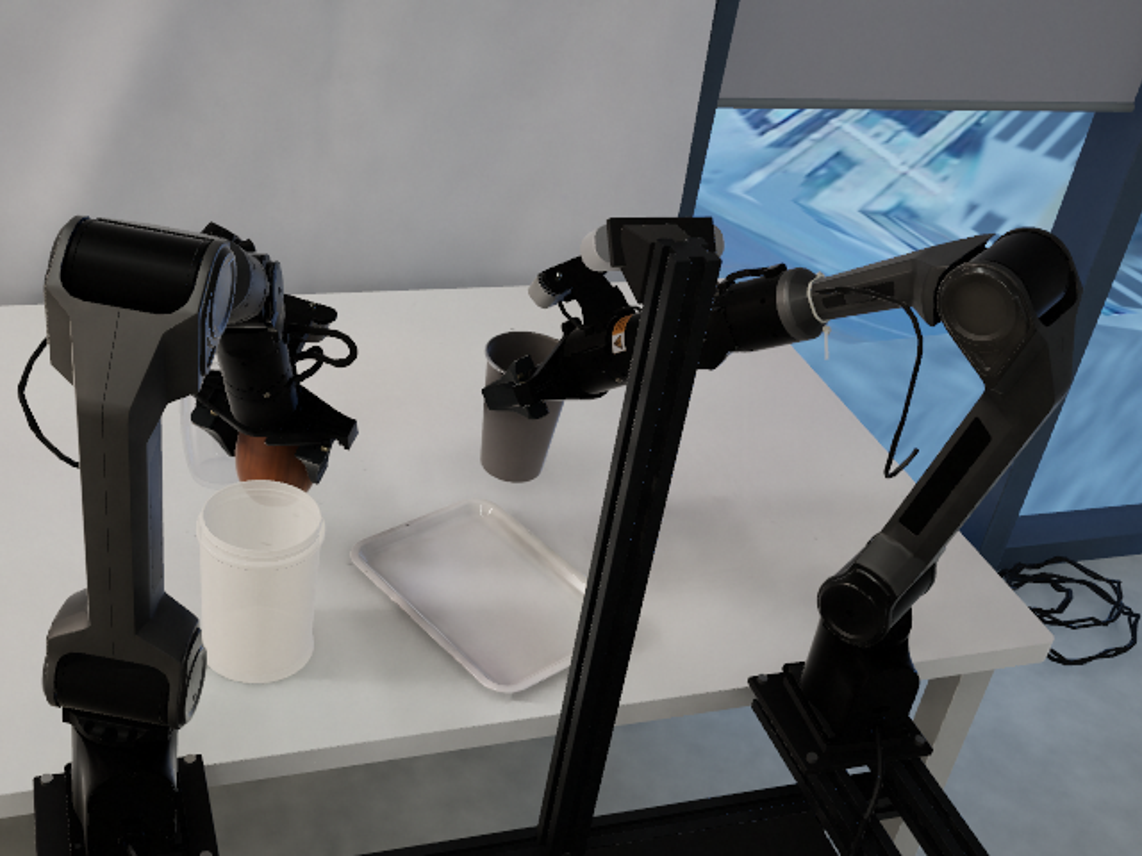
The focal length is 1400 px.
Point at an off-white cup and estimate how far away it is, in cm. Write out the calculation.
Pixel: (277, 567)
Opposite edges: (260, 480), (260, 683)
Apparent span = 683 - 480 = 203 px
Physical span ≈ 16.9 cm
Depth = focal length × physical span / apparent span = 1400 × 16.9 / 203 = 116.6 cm
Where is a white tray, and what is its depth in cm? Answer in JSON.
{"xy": [525, 603], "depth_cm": 130.0}
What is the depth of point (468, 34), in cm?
167.3
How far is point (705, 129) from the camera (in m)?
1.955
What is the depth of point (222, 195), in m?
1.695
